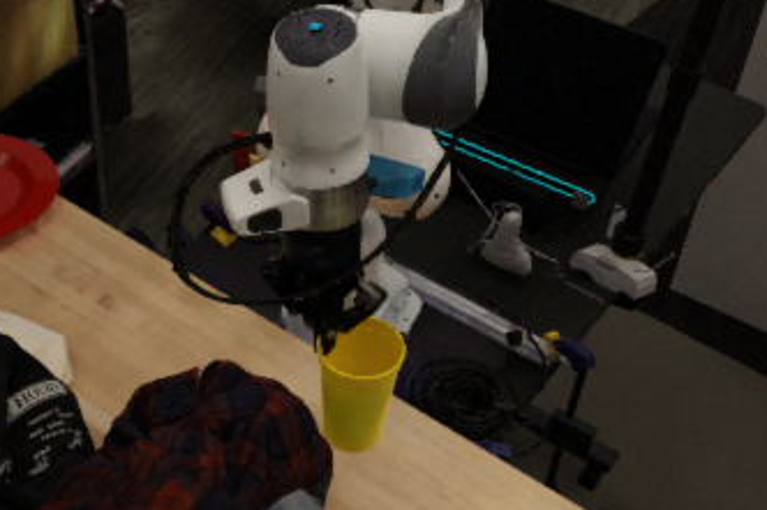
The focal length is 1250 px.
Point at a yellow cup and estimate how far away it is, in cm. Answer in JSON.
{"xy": [366, 409], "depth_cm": 122.6}
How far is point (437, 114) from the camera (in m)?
1.083
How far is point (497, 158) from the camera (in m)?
2.044
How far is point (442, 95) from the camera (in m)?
1.071
